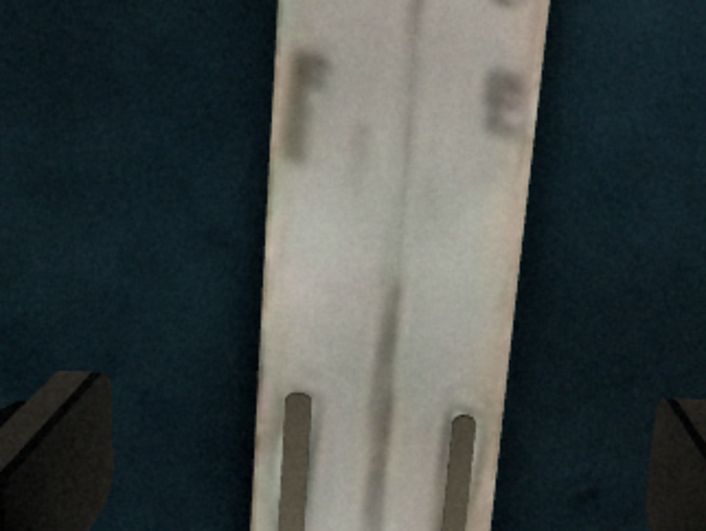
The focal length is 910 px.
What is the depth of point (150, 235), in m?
0.23
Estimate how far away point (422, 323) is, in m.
0.21
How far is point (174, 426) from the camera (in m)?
0.24
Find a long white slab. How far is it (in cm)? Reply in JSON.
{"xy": [382, 339], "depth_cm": 21.5}
